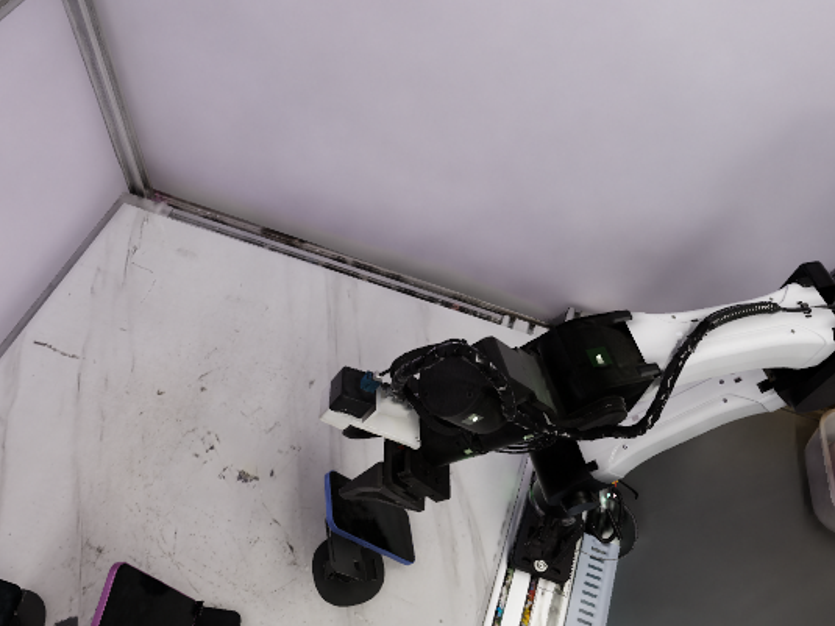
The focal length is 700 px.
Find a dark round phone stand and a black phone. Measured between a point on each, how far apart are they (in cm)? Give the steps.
Dark round phone stand: pixel (339, 561), depth ~ 72.9 cm
Black phone: pixel (136, 600), depth ~ 66.1 cm
Offset in the image plane ~ 18.7 cm
Depth offset = 72.9 - 66.1 = 6.8 cm
Total distance = sqrt(offset in the image plane**2 + depth offset**2) = sqrt(18.7**2 + 6.8**2) = 19.9 cm
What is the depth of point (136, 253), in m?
1.06
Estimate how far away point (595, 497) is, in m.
0.78
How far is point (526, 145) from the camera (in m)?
0.83
